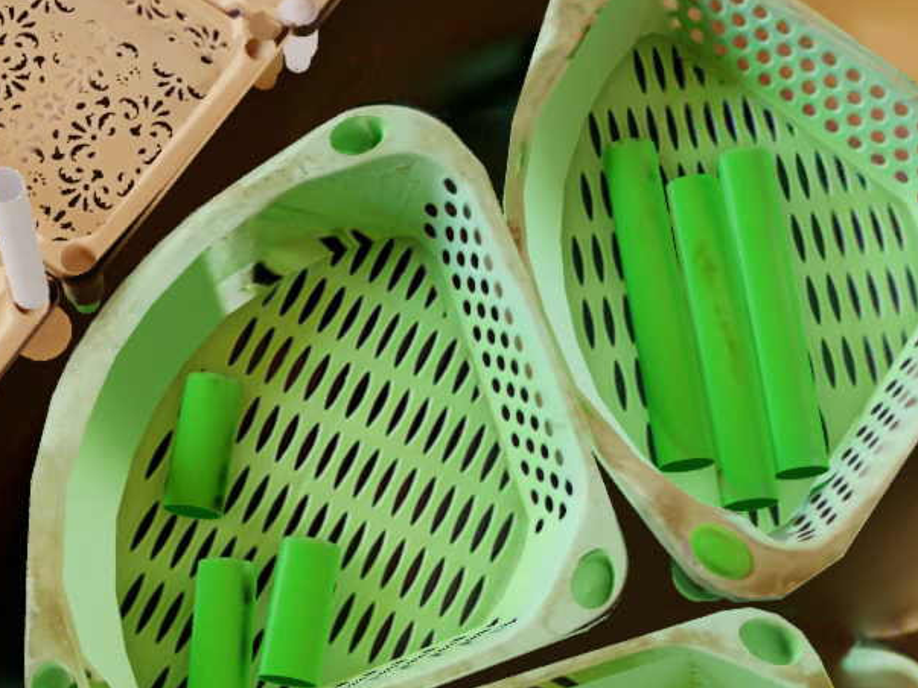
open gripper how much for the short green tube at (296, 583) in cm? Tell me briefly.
My estimate is 3.1 cm.
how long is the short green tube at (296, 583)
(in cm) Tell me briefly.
around 7.8 cm
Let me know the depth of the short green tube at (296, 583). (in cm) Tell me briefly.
That's 97.0 cm.
